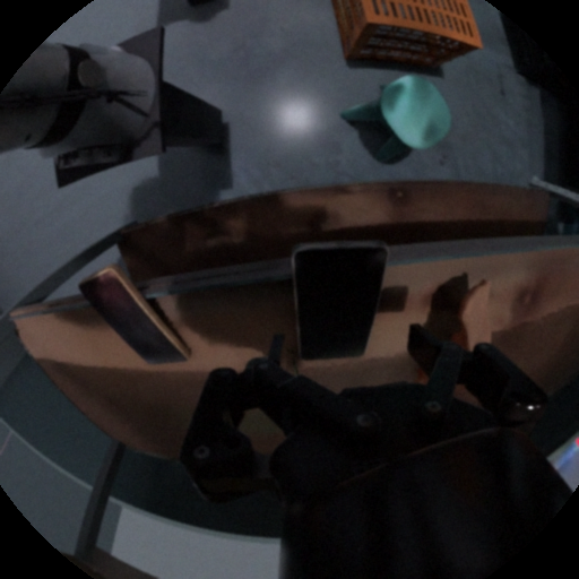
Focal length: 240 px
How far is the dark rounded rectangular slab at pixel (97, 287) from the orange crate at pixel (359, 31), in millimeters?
roughly 754 mm
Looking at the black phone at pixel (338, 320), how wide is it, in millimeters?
My estimate is 73 mm.
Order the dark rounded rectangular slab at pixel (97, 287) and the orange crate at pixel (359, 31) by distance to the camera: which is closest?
The dark rounded rectangular slab is the nearer one.
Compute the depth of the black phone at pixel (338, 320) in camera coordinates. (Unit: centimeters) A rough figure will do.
Close to 22 cm.
